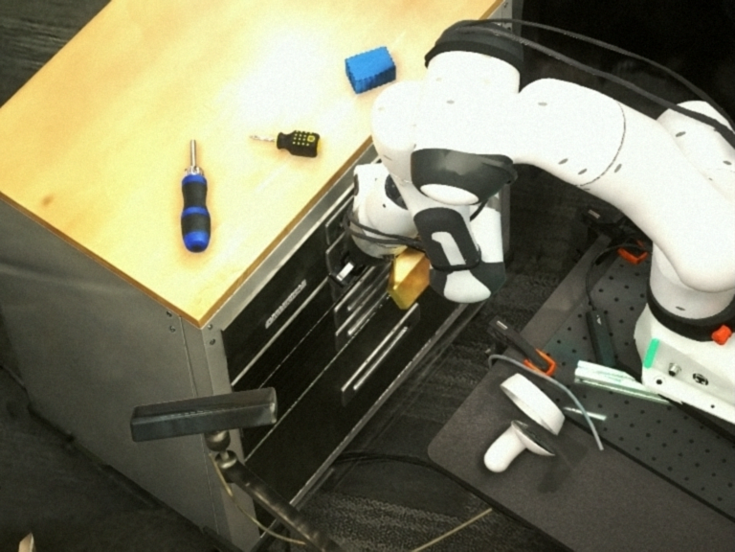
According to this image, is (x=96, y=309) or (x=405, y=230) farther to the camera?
(x=96, y=309)

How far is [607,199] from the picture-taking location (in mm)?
2671

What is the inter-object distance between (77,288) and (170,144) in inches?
9.70

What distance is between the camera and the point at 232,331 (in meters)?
3.098

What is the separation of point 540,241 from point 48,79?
117.7 cm

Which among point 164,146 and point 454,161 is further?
point 164,146

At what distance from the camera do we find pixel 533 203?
4.156 m

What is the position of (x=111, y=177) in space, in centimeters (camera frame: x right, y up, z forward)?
(-35.3, 13.5, 314.3)

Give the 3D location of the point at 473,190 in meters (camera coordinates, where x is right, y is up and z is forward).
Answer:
(0.120, 0.097, 2.593)

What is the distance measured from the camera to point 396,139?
2686 mm

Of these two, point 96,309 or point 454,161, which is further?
point 96,309

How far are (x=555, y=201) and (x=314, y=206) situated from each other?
3.647 ft

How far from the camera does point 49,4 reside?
446.9cm

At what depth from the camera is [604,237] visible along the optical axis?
3200 mm

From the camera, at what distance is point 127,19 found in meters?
3.296

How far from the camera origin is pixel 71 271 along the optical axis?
125.31 inches

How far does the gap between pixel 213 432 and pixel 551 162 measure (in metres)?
0.509

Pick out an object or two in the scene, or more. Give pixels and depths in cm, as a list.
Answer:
- small hub (593, 322): 309.7 cm
- blue grey screwdriver (194, 242): 303.9 cm
- drawer (266, 359): 325.2 cm
- hand controller (545, 410): 296.1 cm
